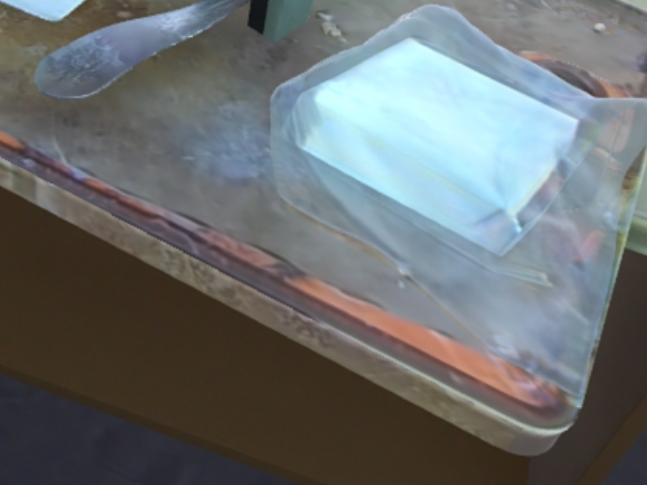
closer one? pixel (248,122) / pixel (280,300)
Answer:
Of pixel (248,122) and pixel (280,300), the camera is closer to pixel (280,300).
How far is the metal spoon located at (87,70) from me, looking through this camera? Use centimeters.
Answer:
The metal spoon located at (87,70) sits 27.9 centimetres from the camera.
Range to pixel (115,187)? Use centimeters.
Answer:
The distance from the camera to pixel (115,187) is 28.3 centimetres.
